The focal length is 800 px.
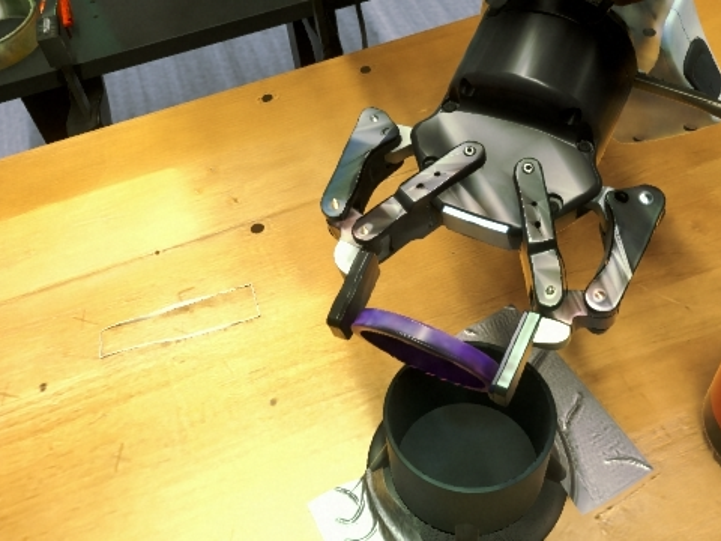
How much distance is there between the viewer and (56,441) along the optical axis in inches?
18.27

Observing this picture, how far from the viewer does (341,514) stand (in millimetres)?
420

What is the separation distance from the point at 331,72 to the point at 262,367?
26.8cm

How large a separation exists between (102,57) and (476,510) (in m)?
0.534

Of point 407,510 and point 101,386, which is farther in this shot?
point 101,386

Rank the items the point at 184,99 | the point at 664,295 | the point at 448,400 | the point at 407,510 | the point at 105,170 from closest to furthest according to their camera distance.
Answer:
the point at 407,510 < the point at 448,400 < the point at 664,295 < the point at 105,170 < the point at 184,99

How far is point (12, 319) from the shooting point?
20.50 inches

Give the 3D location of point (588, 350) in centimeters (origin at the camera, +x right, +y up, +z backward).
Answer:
(13.1, -4.6, -46.4)

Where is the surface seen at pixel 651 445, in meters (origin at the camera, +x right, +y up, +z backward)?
(0.154, -0.092, -0.426)

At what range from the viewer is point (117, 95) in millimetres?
2006

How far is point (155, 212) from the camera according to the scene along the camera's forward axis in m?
0.565

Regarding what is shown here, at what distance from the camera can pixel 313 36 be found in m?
0.766

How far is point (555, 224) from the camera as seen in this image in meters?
0.346

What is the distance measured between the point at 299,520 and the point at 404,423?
7.5 cm

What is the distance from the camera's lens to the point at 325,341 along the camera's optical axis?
486mm

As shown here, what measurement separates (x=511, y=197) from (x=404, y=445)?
0.161 metres

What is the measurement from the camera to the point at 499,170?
13.84 inches

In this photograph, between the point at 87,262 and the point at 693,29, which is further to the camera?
the point at 87,262

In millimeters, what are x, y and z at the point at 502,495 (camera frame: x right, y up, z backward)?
(63, -100, -358)

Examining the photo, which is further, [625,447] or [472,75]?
[625,447]

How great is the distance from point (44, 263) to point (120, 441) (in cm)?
15.5

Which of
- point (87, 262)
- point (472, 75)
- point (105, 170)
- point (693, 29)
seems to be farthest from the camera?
point (105, 170)

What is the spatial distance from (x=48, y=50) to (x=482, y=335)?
43.6 cm
